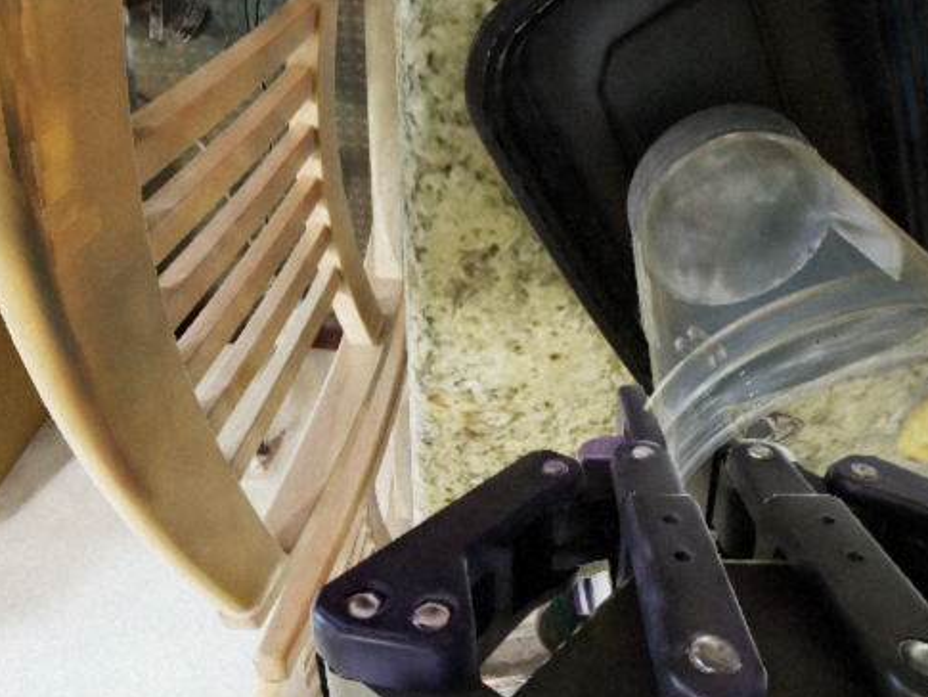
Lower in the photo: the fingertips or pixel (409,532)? Pixel (409,532)
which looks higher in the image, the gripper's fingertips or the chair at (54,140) The chair at (54,140)
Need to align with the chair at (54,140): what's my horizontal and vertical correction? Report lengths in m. 0.204m to the left and 0.070m up
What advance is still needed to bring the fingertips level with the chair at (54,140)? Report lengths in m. Roughly 0.068m
